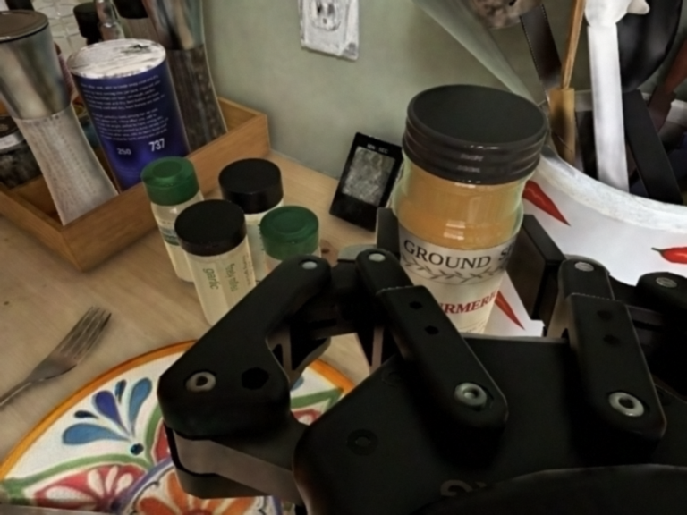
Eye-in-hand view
1. Please compute the straight-line distance between the dark blue canister near (132, 112) and point (256, 180).
Between the dark blue canister near (132, 112) and point (256, 180), the distance is 160 millimetres.
2. Which is nearer in depth, point (242, 358) or the tall salt grinder near (57, 156)?
Weighing point (242, 358) against the tall salt grinder near (57, 156) for camera distance, the nearer is point (242, 358).
3. What's the 3D distance the tall salt grinder near (57, 156) to point (564, 20)?
The distance of the tall salt grinder near (57, 156) from point (564, 20) is about 416 millimetres.
4. Is the distance from the camera to the dark blue canister near (132, 112) smaller than the distance from the camera to point (217, 326)? Yes or no?
no
